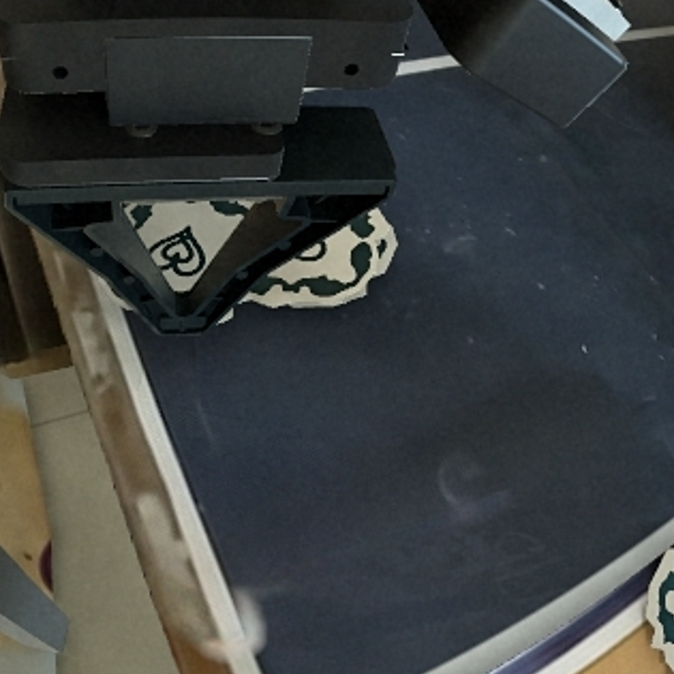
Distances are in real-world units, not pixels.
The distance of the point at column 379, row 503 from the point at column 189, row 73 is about 13.2 centimeters.
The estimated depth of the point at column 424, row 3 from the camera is 14.2 centimeters.
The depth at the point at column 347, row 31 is 9.7 centimeters.
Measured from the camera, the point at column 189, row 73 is 9.7 centimeters away.
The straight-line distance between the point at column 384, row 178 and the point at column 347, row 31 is 2.7 centimeters.
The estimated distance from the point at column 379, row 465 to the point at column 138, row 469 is 6.7 centimeters.
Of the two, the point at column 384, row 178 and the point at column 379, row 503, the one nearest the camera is the point at column 384, row 178.
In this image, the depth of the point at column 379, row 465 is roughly 19.7 centimeters.
